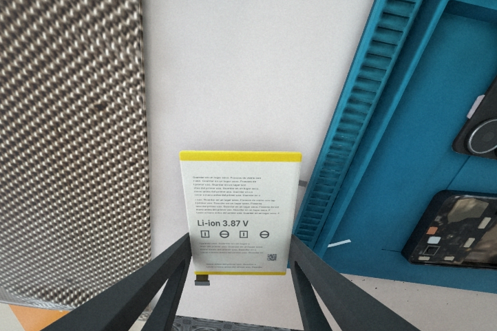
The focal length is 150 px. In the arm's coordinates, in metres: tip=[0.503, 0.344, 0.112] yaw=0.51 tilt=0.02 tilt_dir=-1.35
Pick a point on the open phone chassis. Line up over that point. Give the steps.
Open phone chassis: pixel (483, 234)
Spot straight below the gripper: (242, 208)
Error right in the picture: about 0.208 m
Error up in the picture: about -0.012 m
Picture right, in the arm's axes = (cos(yaw), sin(yaw)) = (cos(0.51), sin(0.51)) = (0.873, 0.488)
Picture up, in the arm's axes = (-sin(yaw), cos(yaw)) = (-0.488, 0.873)
Move = error right * picture right + error up * picture up = 0.208 * (0.873, 0.488) + (-0.012) * (-0.488, 0.873) = (0.187, 0.091) m
New position = tip + move = (0.503, 0.344) + (0.187, 0.091) = (0.690, 0.435) m
Length of the move = sqrt(0.187^2 + 0.091^2) = 0.208 m
Already lined up (within 0.02 m)? 0.208 >= 0.02, so no
